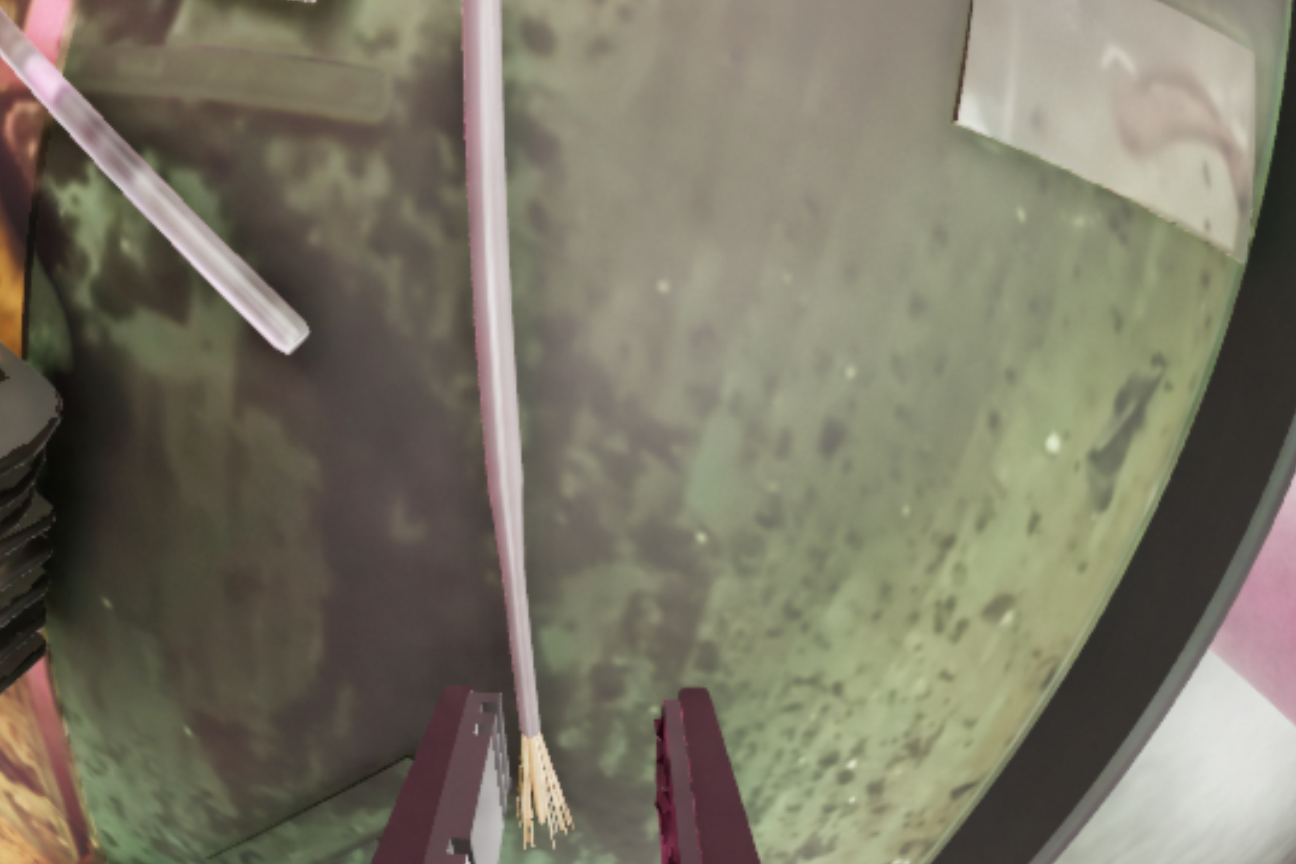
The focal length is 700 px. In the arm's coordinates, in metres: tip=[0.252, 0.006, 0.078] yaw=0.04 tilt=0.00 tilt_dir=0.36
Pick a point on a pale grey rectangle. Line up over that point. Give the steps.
Pale grey rectangle: pixel (1169, 153)
Going straight down, the gripper lands at: (581, 649)
Error right in the picture ≈ 0.092 m
Error up in the picture ≈ 0.082 m
Picture right, in the arm's axes = (cos(yaw), sin(yaw)) = (cos(0.04), sin(0.04)) = (0.999, 0.040)
Picture up, in the arm's axes = (-sin(yaw), cos(yaw)) = (-0.040, 0.999)
Move = error right · picture right + error up · picture up = 0.092 · (0.999, 0.040) + 0.082 · (-0.040, 0.999) = (0.089, 0.086) m
New position = tip + move = (0.252, 0.006) + (0.089, 0.086) = (0.341, 0.092) m
Distance to move = √(0.089² + 0.086²) = 0.124 m
Lined up before the move (within 0.02 m)? 0.124 ≥ 0.02, so no
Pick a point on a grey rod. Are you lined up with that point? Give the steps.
Grey rod: pixel (63, 97)
Going straight down, the gripper lands at: (581, 649)
Error right in the picture ≈ -0.074 m
Error up in the picture ≈ 0.090 m
Picture right, in the arm's axes = (cos(yaw), sin(yaw)) = (cos(0.04), sin(0.04)) = (0.999, 0.040)
Picture up, in the arm's axes = (-sin(yaw), cos(yaw)) = (-0.040, 0.999)
Move = error right · picture right + error up · picture up = -0.074 · (0.999, 0.040) + 0.090 · (-0.040, 0.999) = (-0.078, 0.087) m
New position = tip + move = (0.252, 0.006) + (-0.078, 0.087) = (0.174, 0.093) m
Distance to move = √((-0.078)² + 0.087²) = 0.117 m
Lined up (within 0.02 m)? 0.117 ≥ 0.02, so no
